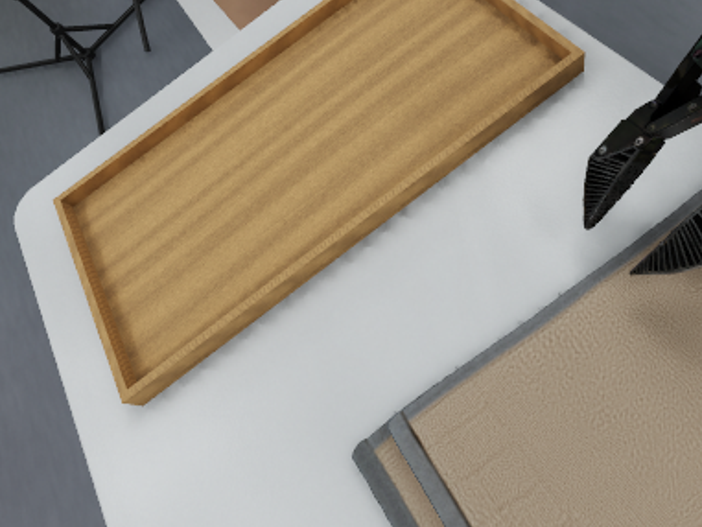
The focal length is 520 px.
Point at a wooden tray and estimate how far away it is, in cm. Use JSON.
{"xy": [419, 183], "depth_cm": 45.4}
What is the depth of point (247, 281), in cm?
47.3
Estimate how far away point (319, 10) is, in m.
0.570
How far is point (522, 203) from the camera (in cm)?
44.0
